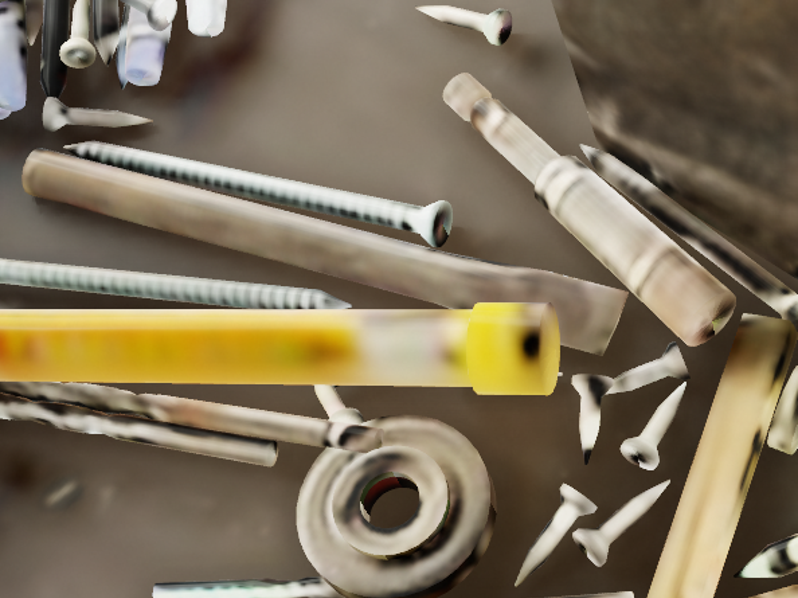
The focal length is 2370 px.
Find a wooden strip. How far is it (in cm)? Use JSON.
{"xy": [715, 454], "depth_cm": 36.7}
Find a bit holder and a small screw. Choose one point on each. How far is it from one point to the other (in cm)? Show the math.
Bit holder: at (683, 299), depth ≈ 37.6 cm
Small screw: at (644, 454), depth ≈ 37.3 cm
Difference in the image plane ≈ 2.5 cm
Depth difference = 37.6 - 37.3 = 0.3 cm
Straight-line distance = √(difference in the image plane² + depth difference²) = √(2.5² + 0.3²) = 2.5 cm
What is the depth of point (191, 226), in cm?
41.7
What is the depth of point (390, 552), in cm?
37.4
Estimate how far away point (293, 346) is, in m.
0.384
